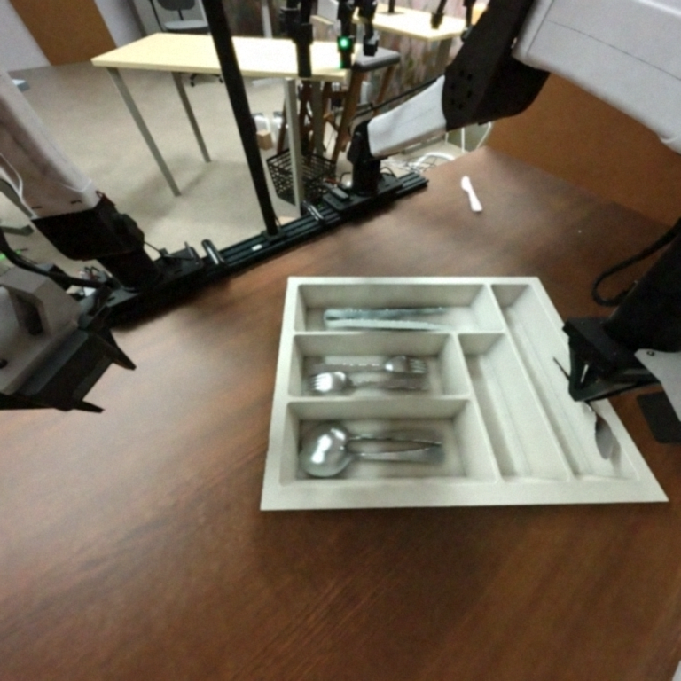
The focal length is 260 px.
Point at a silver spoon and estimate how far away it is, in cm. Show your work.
Location: (320, 468)
Opposite edges: (298, 464), (444, 451)
Apparent span = √((444 - 298)² + (464 - 451)²) = 147 px
Actual span ≈ 19.1 cm
Distance = focal length × actual span / apparent span = 260 × 19.1 / 147 = 33.8 cm
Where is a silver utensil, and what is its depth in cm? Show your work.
Location: (403, 362)
Opposite edges: (308, 366), (425, 364)
Apparent span = √((425 - 308)² + (366 - 364)²) = 117 px
Actual span ≈ 18.3 cm
Distance = focal length × actual span / apparent span = 260 × 18.3 / 117 = 40.7 cm
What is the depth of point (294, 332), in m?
0.382
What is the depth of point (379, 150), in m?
0.464
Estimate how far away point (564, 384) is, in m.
0.374
